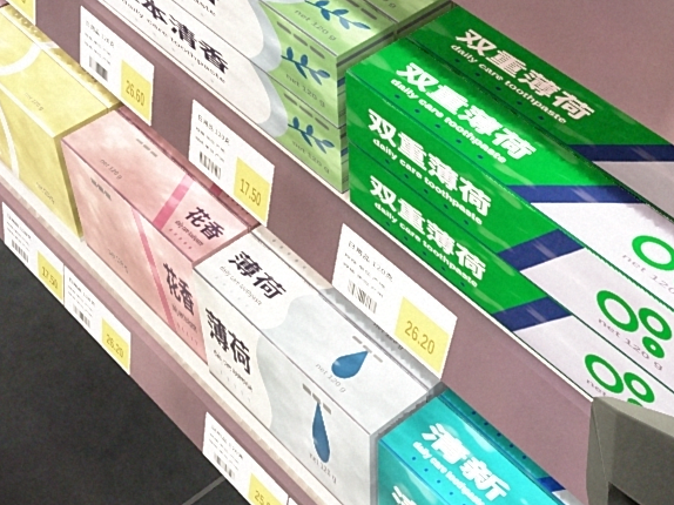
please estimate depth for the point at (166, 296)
35.3 inches.
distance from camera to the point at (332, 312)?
31.2 inches.
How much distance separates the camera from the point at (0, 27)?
38.9 inches.
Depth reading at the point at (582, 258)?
21.1 inches.
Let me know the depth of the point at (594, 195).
21.7 inches.
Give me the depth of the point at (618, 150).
22.4 inches.
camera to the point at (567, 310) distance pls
22.3 inches.
